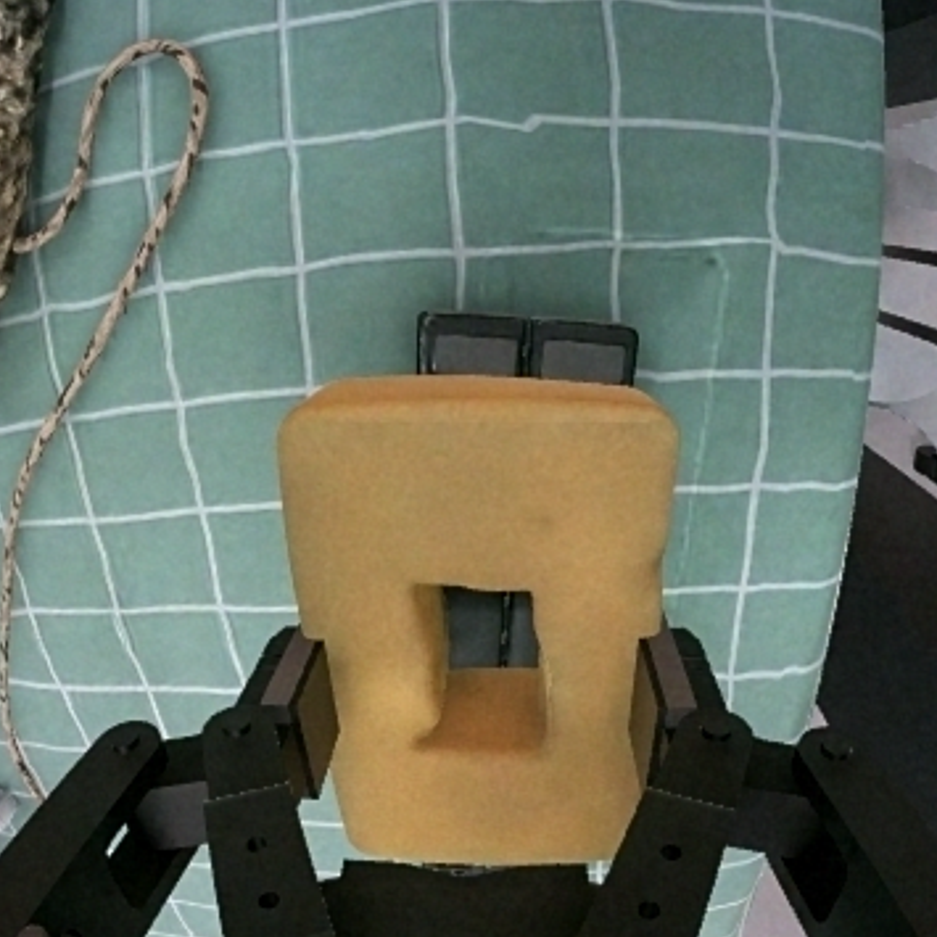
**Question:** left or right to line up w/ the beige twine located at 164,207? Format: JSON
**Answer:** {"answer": "left"}

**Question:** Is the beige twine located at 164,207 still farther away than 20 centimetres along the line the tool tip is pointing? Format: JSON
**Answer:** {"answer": false}

